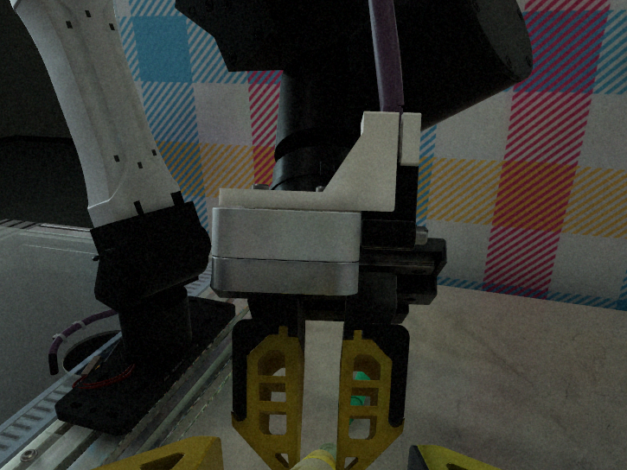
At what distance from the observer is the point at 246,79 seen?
2.231 ft

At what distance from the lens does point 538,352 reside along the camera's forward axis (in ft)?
1.591

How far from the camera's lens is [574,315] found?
1.809 feet

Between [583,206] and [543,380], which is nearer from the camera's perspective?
[543,380]

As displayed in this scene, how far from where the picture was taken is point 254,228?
0.417ft

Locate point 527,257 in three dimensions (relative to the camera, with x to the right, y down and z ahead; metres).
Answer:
(0.295, 0.032, 0.638)

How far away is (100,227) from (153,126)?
0.403 meters

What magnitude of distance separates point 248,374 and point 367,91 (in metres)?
0.127

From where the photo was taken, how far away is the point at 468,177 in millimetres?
626

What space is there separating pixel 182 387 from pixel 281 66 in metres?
0.319

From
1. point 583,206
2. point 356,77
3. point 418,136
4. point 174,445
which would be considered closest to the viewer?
point 174,445

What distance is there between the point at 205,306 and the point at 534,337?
0.370m

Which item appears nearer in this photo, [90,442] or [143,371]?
[90,442]

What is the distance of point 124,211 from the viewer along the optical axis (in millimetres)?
373

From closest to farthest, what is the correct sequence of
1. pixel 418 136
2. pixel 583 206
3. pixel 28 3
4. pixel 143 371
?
1. pixel 418 136
2. pixel 28 3
3. pixel 143 371
4. pixel 583 206

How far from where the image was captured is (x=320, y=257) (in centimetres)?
12.7

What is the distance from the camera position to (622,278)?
1.992 feet

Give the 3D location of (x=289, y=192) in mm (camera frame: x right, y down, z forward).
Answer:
(-7, -12, 137)

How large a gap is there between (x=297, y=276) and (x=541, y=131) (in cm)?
55.3

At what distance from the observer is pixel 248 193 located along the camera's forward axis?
0.138 m

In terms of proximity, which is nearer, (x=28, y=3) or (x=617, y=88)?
(x=28, y=3)

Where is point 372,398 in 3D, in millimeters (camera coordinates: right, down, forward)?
(26, 73, 208)

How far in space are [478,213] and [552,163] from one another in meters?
0.109
